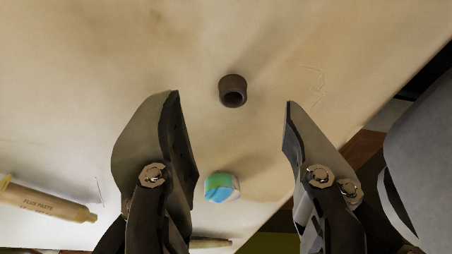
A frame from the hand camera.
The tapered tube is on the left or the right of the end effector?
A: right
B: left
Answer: B
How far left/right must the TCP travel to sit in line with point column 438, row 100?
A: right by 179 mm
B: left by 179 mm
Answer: A
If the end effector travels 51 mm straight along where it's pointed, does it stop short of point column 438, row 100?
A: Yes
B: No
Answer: A
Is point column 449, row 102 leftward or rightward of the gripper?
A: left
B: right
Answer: B
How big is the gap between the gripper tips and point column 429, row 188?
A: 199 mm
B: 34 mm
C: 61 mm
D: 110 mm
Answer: A
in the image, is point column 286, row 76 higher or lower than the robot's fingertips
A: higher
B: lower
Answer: A
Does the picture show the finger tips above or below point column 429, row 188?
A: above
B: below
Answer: A
